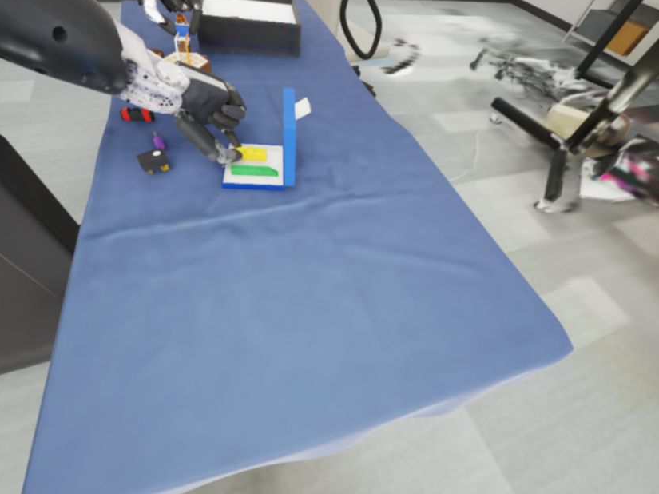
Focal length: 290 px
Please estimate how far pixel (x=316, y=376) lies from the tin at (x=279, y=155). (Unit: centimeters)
About 39.1 centimeters.
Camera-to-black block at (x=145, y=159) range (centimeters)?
About 44.0 centimeters.
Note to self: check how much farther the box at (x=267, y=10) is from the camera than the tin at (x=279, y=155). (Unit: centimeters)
About 38.8 centimeters.
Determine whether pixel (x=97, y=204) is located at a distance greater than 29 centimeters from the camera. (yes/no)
Yes.
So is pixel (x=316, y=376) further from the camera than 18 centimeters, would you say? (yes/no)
Yes.
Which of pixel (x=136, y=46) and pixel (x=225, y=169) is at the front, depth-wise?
Pixel (x=136, y=46).
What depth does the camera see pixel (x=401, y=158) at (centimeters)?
About 59.4 centimeters.
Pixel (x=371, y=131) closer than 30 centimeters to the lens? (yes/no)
No.
